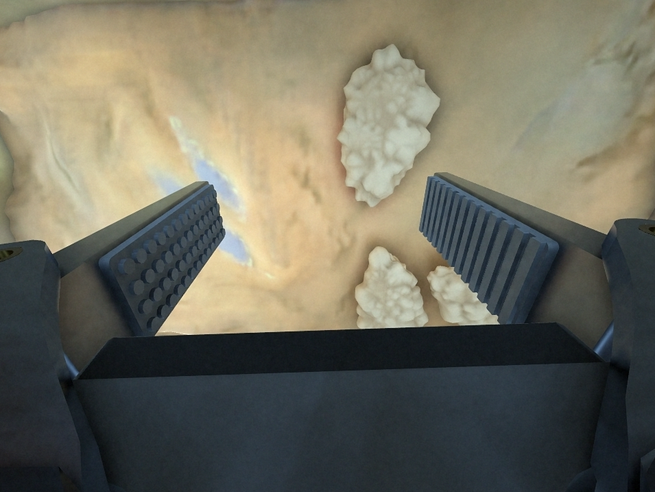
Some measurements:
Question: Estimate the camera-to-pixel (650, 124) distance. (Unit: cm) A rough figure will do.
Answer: About 17cm.

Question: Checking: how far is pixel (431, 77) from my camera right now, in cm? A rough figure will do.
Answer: About 17cm.

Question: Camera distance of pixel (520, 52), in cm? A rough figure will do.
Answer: About 16cm.

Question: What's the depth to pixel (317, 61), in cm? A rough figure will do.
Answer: About 17cm.

